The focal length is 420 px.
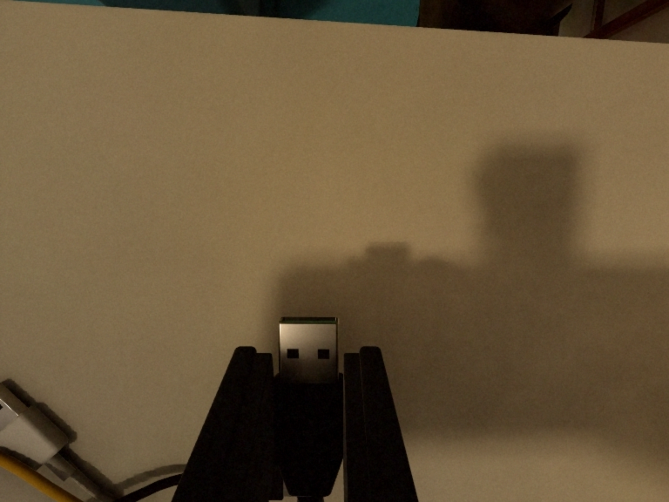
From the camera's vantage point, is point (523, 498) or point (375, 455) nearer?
point (375, 455)

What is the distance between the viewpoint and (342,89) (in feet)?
0.409

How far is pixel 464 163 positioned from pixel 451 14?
0.790 metres

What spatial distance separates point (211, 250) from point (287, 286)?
0.086ft

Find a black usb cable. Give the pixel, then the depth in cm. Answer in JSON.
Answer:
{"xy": [156, 485], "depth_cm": 13.6}

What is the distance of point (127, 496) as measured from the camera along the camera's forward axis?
13.4cm

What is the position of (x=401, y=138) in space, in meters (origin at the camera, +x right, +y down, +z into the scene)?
(0.020, -0.034, 0.127)

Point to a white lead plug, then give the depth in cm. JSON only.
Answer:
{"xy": [23, 430], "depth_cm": 13.3}

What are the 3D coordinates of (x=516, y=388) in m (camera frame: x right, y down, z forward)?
(0.062, 0.047, 0.142)

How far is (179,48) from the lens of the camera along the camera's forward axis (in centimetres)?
12.2

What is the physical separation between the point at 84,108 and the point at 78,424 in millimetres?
103

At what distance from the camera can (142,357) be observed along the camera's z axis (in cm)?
13.8

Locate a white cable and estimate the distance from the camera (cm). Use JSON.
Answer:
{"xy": [95, 491], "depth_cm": 14.3}

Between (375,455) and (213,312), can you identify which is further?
(213,312)

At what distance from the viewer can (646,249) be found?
0.443 feet

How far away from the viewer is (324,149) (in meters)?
0.128

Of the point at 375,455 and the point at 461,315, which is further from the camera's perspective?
the point at 461,315

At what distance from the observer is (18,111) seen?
12.4cm

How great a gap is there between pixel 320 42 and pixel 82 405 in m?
0.139

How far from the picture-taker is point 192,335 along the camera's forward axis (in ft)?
0.449

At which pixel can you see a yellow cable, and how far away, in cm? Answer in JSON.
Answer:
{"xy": [25, 474], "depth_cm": 13.1}
